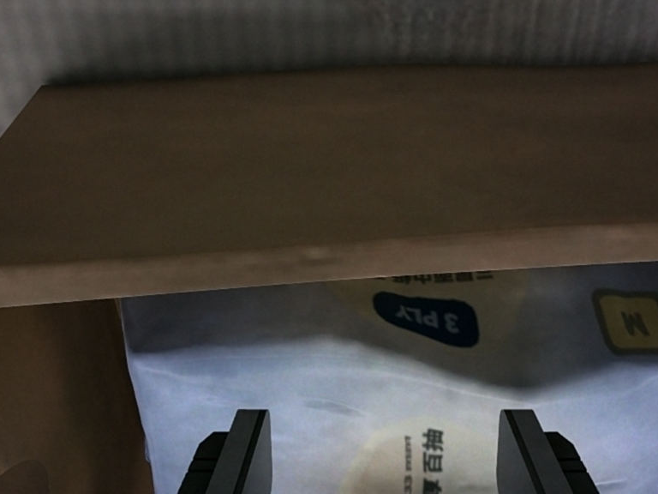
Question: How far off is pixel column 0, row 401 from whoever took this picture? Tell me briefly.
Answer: It's roughly 216 mm from the lens.

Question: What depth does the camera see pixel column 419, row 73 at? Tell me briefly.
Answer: I'd say 255 mm.

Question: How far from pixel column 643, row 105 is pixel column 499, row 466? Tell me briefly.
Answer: Roughly 139 mm in a straight line.

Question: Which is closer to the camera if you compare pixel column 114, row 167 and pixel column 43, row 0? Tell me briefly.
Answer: It's pixel column 114, row 167.

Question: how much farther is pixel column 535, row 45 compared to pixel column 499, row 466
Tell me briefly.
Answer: By about 101 mm.

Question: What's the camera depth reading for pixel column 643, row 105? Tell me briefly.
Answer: Its depth is about 232 mm.

